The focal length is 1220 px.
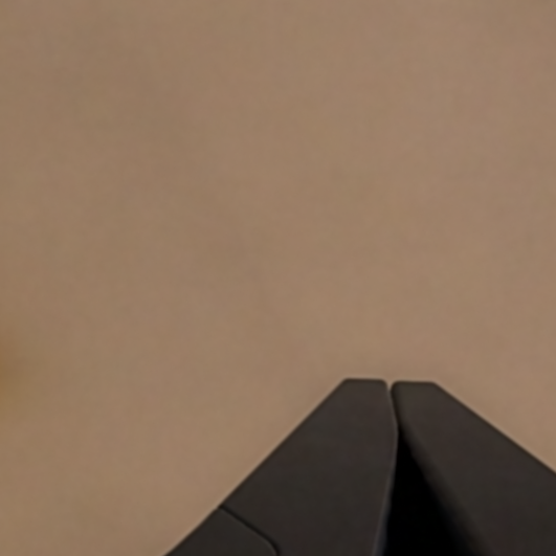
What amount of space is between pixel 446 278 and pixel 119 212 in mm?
44

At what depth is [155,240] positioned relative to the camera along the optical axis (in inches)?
6.31

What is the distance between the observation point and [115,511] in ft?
0.488

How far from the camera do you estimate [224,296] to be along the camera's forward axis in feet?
0.517

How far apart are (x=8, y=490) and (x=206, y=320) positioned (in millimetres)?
32

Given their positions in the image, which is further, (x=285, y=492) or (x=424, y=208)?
(x=424, y=208)

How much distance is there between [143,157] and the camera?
6.46 inches

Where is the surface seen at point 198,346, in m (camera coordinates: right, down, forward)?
(-0.010, 0.009, 0.155)

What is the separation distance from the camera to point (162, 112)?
6.54 inches

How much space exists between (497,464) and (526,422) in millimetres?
66

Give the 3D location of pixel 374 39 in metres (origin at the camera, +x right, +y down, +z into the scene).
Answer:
(0.013, -0.033, 0.170)

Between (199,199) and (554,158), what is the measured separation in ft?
0.157

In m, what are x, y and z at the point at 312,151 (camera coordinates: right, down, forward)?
(0.005, -0.017, 0.164)

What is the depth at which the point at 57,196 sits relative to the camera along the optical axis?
0.533 feet

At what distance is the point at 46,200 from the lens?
162 mm

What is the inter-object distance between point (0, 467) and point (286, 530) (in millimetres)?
83

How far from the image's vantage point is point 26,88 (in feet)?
0.550

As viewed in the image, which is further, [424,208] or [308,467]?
[424,208]

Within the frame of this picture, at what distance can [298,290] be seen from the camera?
158 mm

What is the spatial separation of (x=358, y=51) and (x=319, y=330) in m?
0.040
